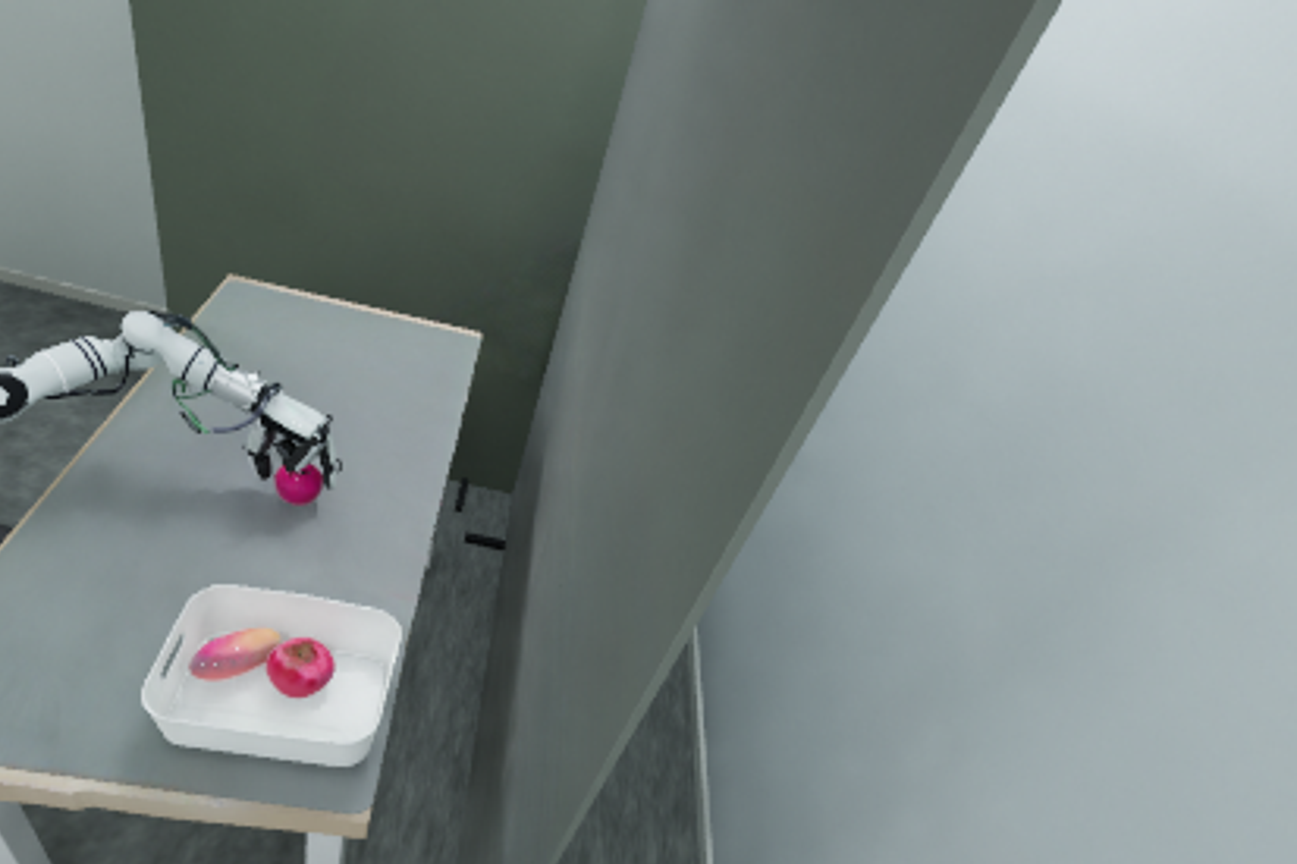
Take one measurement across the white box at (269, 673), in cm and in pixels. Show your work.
Real span ≈ 29.6 cm
Edges: (157, 658), (386, 689)
Span in the image = √((386 − 157)² + (689 − 658)²) = 231 px
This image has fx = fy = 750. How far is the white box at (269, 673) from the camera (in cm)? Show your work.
Depth = focal length × real span ÷ span in the image = 750 × 29.6 ÷ 231 = 96.1 cm
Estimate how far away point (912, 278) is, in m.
1.491
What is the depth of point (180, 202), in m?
1.982
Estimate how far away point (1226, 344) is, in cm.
79.3
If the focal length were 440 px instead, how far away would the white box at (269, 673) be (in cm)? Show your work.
Depth = focal length × real span ÷ span in the image = 440 × 29.6 ÷ 231 = 56.4 cm
